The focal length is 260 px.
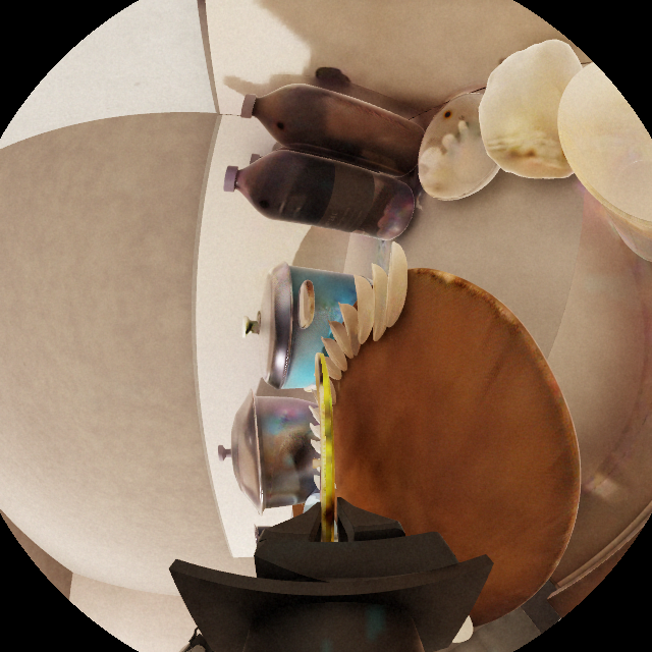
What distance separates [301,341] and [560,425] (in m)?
0.35

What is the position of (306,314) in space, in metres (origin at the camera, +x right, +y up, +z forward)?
(-0.028, 0.017, 0.365)

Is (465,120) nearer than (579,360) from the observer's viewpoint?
No

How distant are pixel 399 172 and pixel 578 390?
0.45m

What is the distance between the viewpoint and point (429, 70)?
0.22 meters

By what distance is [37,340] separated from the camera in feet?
1.51

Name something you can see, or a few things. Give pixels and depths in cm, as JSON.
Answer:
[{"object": "domed lid", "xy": [246, 463], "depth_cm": 47.6}, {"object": "cooker", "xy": [271, 346], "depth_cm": 40.3}, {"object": "yellowish lid", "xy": [325, 464], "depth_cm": 13.6}, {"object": "dark container", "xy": [292, 196], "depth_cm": 34.9}, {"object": "dark bottle", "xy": [374, 133], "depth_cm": 33.4}]

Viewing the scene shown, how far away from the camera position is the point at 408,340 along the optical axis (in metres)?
0.22

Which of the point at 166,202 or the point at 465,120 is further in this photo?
the point at 166,202

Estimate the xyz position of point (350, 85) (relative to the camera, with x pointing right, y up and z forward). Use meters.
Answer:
(0.044, 0.423, 0.314)

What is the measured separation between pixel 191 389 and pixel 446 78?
94.1cm

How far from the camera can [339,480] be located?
33.2 centimetres

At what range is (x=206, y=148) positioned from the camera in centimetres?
48.4

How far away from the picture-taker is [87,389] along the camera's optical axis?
1.892 ft

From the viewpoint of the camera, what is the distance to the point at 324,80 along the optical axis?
31.1cm

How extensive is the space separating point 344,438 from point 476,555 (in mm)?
234

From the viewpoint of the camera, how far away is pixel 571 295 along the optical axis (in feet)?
0.56

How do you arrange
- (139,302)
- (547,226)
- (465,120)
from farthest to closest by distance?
1. (139,302)
2. (465,120)
3. (547,226)
